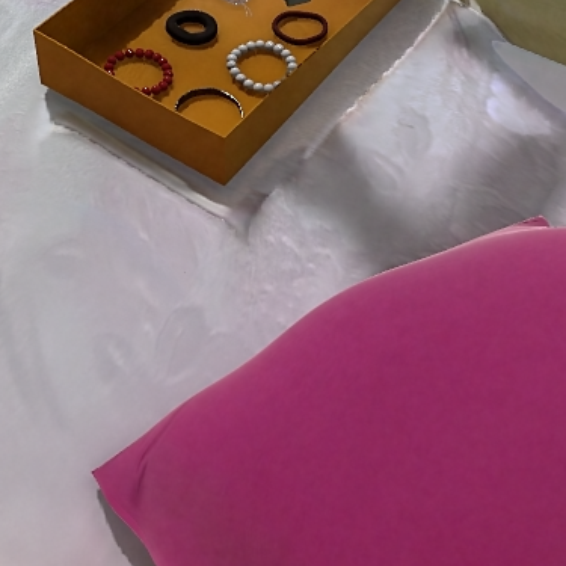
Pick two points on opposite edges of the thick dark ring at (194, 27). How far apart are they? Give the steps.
Real size ~ 4.9 cm
Edges: (164, 27), (216, 27)
Size in pixels = 216 - 164 = 52 px
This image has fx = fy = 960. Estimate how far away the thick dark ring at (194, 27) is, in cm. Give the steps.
Distance from the camera = focal length * real size / size in pixels = 960 * 4.9 / 52 = 90.5 cm
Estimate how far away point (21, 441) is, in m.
0.721
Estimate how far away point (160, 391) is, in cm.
74.0
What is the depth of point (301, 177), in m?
0.831
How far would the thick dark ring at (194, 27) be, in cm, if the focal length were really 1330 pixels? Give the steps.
Distance from the camera = focal length * real size / size in pixels = 1330 * 4.9 / 52 = 125.3 cm
